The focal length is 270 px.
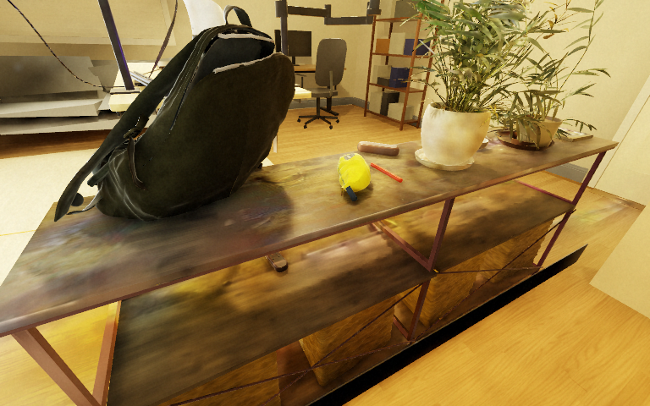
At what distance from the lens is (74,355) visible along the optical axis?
3.486 ft

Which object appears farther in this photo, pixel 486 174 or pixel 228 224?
pixel 486 174

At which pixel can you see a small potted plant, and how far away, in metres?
[551,69], 0.879 metres

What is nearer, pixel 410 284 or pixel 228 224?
pixel 228 224

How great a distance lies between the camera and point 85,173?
47.8 centimetres

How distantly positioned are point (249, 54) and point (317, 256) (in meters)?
0.618

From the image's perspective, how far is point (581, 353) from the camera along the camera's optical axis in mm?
1131

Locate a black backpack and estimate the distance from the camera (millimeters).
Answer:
(173, 166), 473 millimeters

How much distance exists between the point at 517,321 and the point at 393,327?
2.056ft

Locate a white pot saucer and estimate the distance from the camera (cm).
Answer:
(466,165), 78.3 cm

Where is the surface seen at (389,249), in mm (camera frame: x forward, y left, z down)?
(955, -227, 162)

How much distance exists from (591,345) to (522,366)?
0.367 meters

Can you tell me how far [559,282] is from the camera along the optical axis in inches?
57.94

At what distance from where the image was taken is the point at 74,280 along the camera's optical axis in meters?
0.408

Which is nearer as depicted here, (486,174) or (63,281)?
(63,281)

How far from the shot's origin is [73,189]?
472mm

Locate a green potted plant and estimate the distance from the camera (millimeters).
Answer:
(455, 138), 734 millimeters

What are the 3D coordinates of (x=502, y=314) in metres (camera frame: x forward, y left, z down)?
(1.284, -0.836, 0.525)

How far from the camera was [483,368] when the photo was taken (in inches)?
41.96

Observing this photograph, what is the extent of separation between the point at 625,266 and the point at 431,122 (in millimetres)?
1383

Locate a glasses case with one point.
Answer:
(391,151)

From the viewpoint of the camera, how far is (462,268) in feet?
3.392
